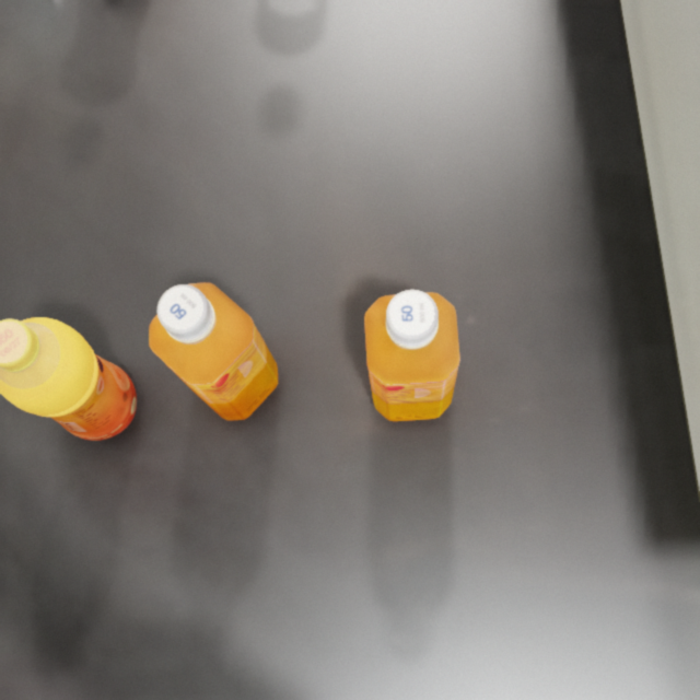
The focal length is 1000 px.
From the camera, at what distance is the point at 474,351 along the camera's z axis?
2.680 feet

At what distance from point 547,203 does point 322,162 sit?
0.196m

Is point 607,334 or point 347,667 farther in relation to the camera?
point 607,334

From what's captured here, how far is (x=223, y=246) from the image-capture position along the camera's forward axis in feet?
2.795

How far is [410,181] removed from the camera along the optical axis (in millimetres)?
857

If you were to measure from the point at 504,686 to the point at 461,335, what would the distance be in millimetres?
276

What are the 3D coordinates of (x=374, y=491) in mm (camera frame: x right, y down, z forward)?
(20, 113, 793)

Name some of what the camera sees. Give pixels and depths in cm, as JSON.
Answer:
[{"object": "yellow capped juice bottle", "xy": [85, 383], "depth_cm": 68.1}, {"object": "white capped juice bottle", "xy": [233, 349], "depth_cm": 66.3}]

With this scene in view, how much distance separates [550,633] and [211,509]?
281 mm

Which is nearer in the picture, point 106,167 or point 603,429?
point 603,429

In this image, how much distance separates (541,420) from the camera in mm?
800

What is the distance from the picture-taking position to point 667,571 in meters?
0.766

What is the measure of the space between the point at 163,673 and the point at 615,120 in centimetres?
58.8

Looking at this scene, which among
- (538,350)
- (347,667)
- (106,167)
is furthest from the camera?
(106,167)

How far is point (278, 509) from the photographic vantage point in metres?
0.794

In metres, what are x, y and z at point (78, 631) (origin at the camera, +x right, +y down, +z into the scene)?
(-0.212, 0.220, 0.780)

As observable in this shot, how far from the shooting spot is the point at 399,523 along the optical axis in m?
0.786

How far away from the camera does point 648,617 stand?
0.758 meters
